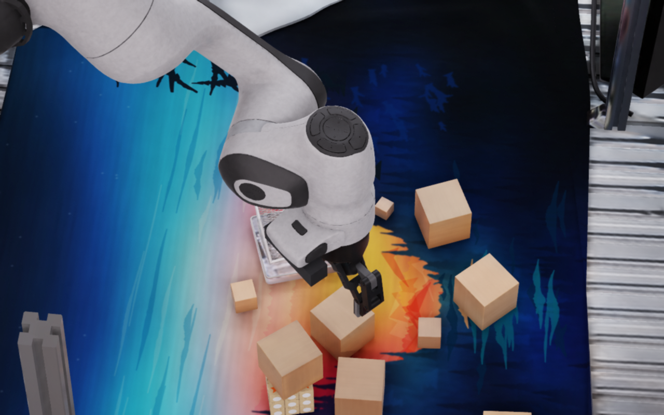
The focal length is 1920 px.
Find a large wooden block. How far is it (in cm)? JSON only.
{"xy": [494, 284], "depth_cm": 249.4}
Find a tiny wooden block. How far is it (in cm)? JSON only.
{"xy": [383, 211], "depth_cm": 261.2}
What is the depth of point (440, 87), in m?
2.756
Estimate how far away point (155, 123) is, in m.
2.725
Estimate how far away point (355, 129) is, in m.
2.168
